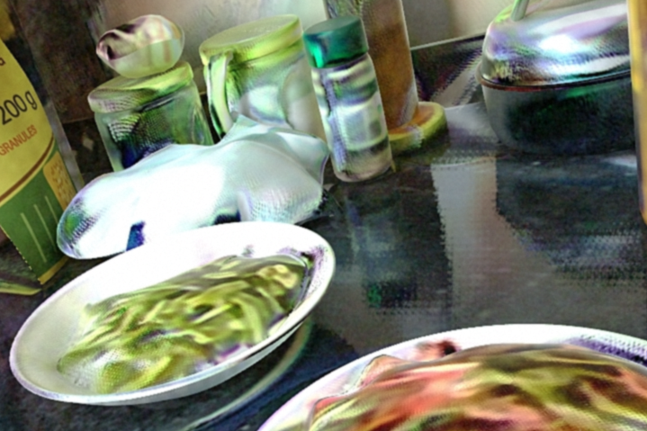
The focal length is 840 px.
the green capped spice bottle seen at (358, 85) max extent = 0.080 meters
the green capped spice bottle seen at (358, 85) grasp width = 0.042 meters
